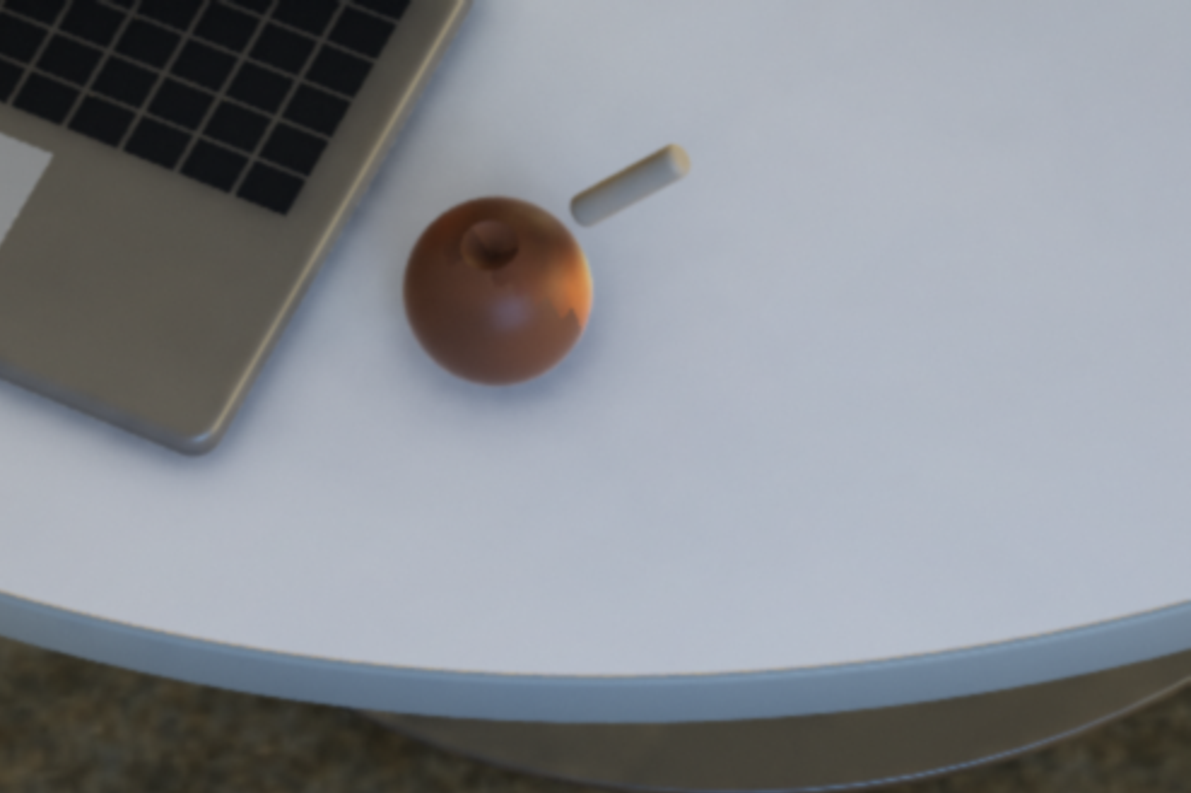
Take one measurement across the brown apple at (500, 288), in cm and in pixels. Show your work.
Actual size ~ 6.4 cm
Opposite edges: (430, 358), (565, 224)
Size in pixels = sqrt((565 - 430)**2 + (358 - 224)**2) = 190 px
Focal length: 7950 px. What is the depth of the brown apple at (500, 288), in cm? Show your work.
Distance from the camera = focal length * actual size / size in pixels = 7950 * 6.4 / 190 = 267.8 cm
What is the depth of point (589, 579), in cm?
265.0
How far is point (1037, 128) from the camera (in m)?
2.708
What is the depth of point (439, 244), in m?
2.657
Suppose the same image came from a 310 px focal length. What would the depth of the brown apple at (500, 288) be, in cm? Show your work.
Distance from the camera = focal length * actual size / size in pixels = 310 * 6.4 / 190 = 10.4 cm
